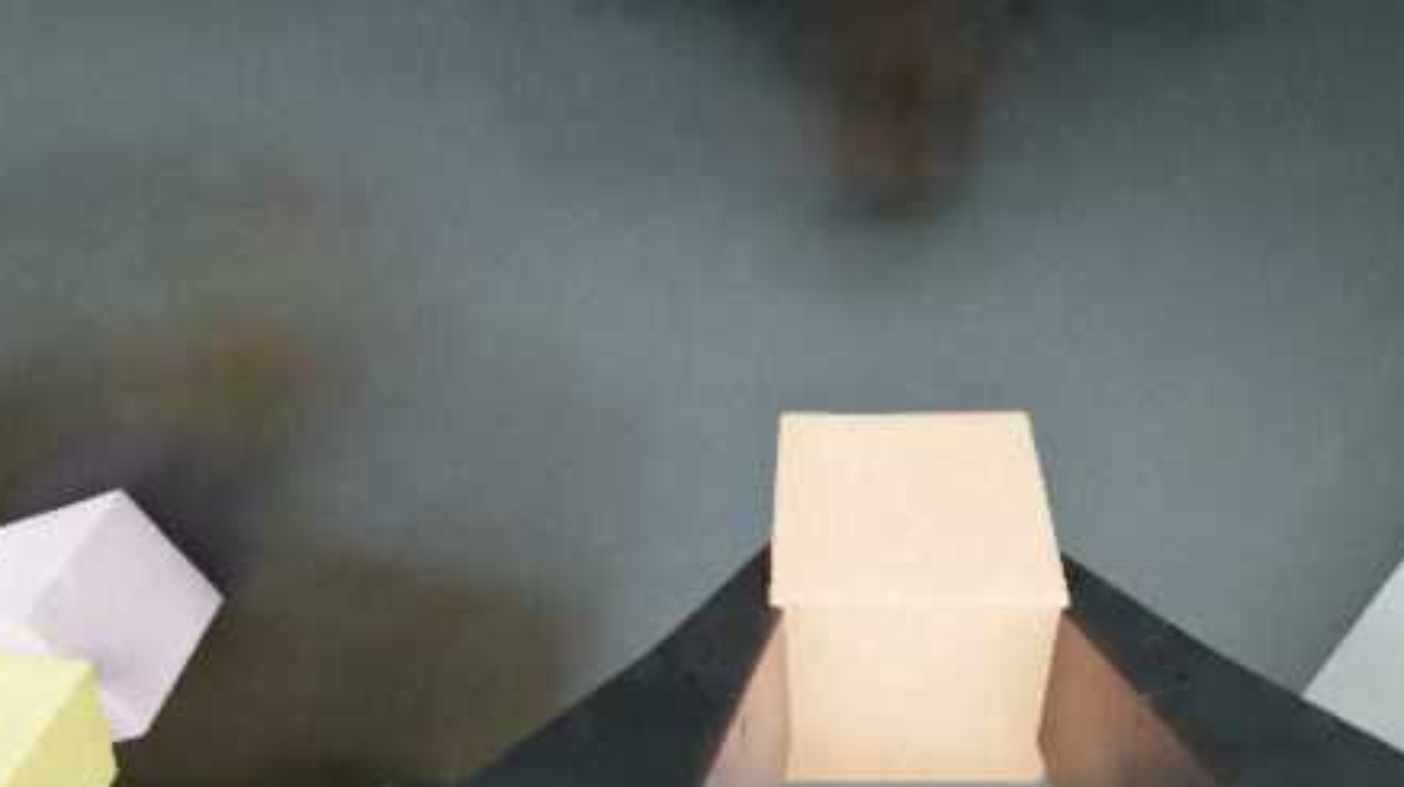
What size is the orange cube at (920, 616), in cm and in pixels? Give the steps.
Real size ≈ 4.7 cm
Edges: (920, 414), (920, 779)
Apparent size = 779 − 414 = 365 px
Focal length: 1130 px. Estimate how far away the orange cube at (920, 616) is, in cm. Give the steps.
Depth = focal length × real size / apparent size = 1130 × 4.7 / 365 = 14.6 cm
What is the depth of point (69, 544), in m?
0.220
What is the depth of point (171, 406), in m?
0.221
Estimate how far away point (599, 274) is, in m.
0.204
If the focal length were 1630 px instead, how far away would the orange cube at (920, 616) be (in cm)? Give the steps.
Depth = focal length × real size / apparent size = 1630 × 4.7 / 365 = 21.0 cm
